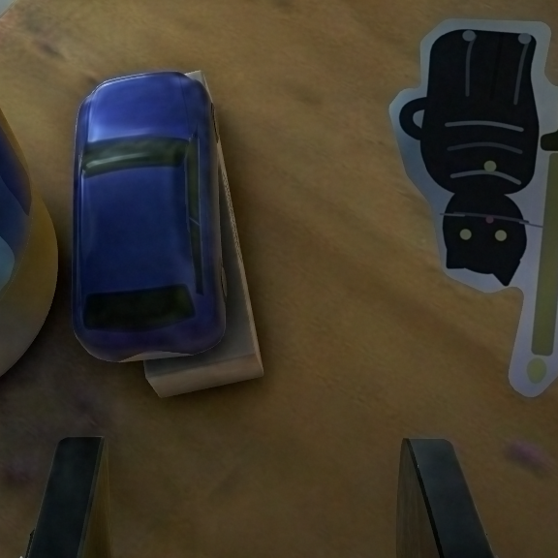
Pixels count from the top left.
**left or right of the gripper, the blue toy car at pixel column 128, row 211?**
Left.

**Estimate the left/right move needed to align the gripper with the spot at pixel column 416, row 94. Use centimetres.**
4.2 centimetres right.

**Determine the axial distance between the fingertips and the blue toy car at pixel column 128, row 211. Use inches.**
Approximately 3.3 inches.

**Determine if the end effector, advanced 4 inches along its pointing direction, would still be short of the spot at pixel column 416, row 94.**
Yes.

